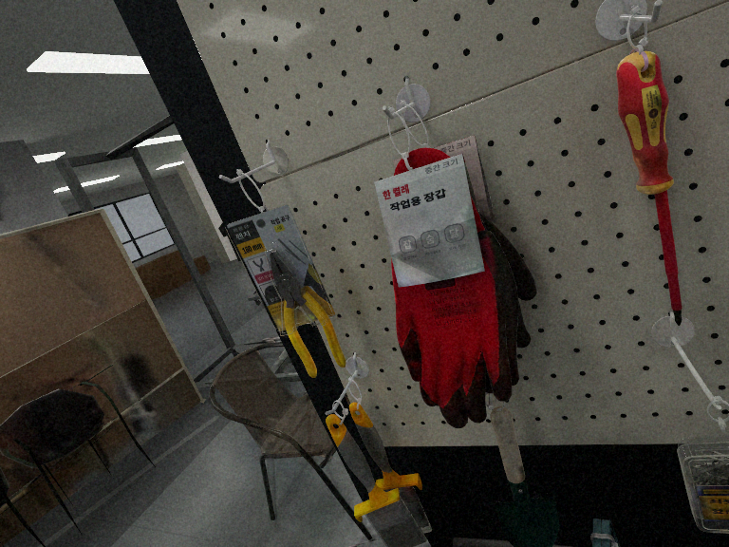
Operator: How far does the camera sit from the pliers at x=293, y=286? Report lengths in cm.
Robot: About 43 centimetres.
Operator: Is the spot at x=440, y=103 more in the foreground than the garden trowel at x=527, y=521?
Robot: Yes.
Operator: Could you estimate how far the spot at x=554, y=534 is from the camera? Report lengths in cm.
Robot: About 46 centimetres.
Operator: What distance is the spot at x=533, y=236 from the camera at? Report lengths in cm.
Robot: About 41 centimetres.
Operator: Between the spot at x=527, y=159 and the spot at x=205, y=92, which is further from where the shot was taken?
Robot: The spot at x=205, y=92.
